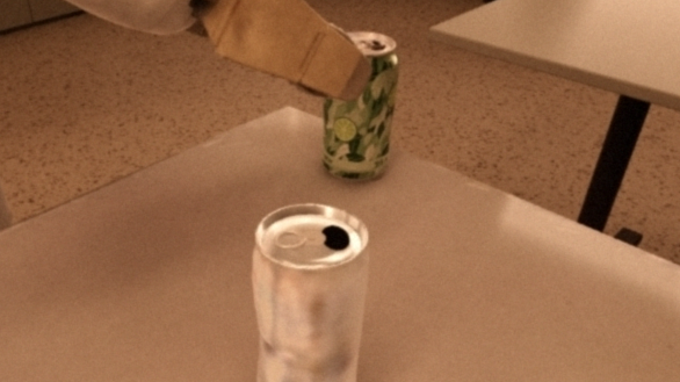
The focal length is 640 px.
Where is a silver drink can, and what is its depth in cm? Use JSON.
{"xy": [299, 326], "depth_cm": 29.1}
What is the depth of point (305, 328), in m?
0.291
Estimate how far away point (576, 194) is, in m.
2.133
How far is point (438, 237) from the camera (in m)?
0.513
